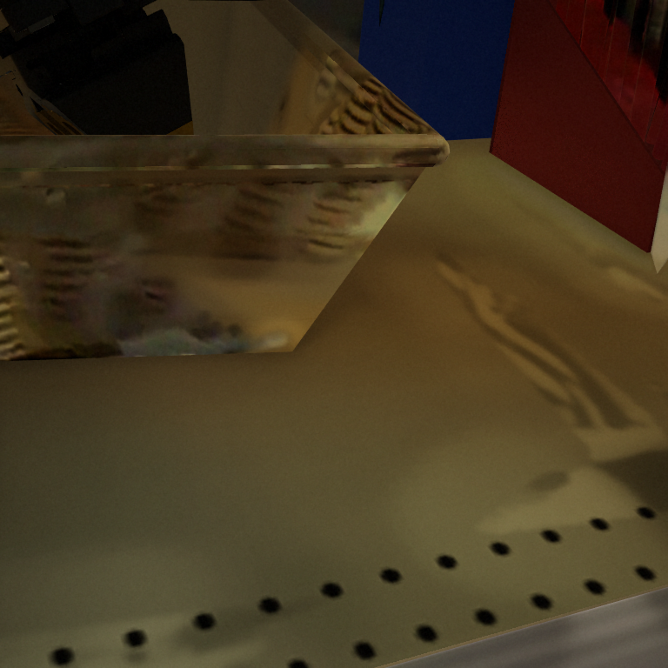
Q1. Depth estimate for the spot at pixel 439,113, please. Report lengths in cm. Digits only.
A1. 61.1

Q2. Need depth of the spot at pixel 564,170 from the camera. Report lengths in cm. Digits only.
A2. 54.8

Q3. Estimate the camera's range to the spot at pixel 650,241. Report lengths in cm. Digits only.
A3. 49.4

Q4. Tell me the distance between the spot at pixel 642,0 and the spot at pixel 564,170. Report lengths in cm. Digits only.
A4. 9.4

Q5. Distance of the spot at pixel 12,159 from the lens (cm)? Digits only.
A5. 29.8

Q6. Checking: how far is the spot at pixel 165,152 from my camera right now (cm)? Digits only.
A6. 31.0

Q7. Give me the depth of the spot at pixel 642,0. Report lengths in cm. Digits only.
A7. 52.0

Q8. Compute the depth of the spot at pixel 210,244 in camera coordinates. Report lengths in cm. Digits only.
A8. 34.1

